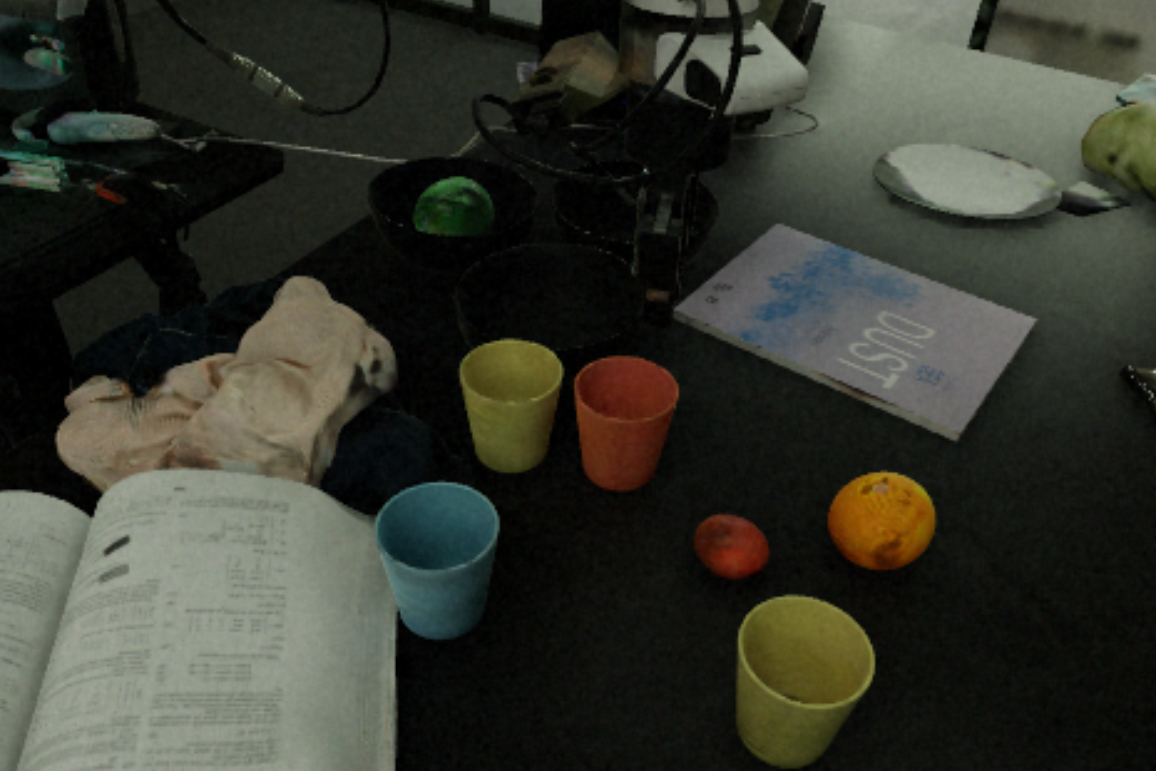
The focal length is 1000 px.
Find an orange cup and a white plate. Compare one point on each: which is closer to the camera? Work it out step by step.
Orange cup: pixel (622, 401), depth ~ 79.1 cm
White plate: pixel (963, 170), depth ~ 122.6 cm
Comparison: 79.1 < 122.6
Answer: orange cup
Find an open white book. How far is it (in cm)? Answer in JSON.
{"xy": [165, 724], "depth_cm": 54.7}
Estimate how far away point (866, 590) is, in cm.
71.5
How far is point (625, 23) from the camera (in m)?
0.634
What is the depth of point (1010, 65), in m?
1.506
